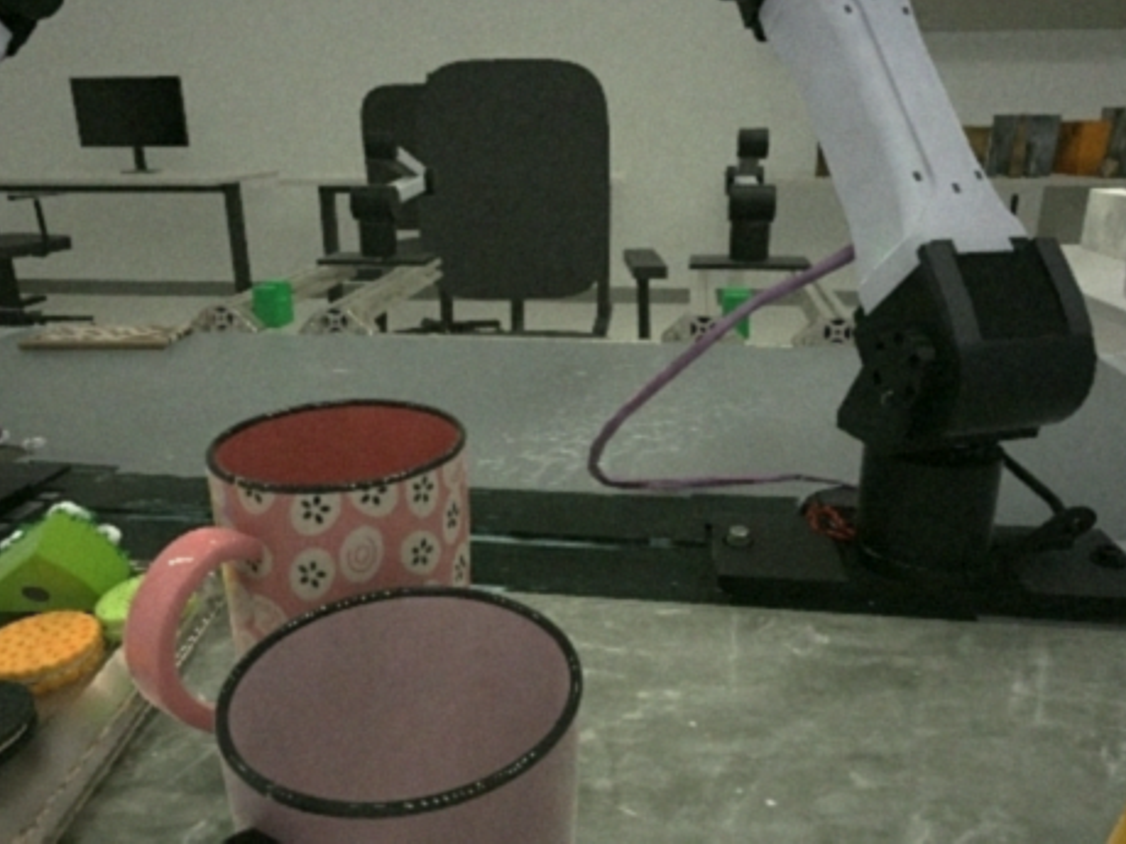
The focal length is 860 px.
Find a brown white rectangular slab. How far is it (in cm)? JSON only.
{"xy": [152, 341], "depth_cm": 87.8}
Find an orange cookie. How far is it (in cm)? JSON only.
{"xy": [35, 647], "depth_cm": 35.4}
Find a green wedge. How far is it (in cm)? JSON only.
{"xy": [67, 536], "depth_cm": 38.3}
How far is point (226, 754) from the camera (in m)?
0.190
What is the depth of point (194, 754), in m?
0.314
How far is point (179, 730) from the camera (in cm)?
32.7
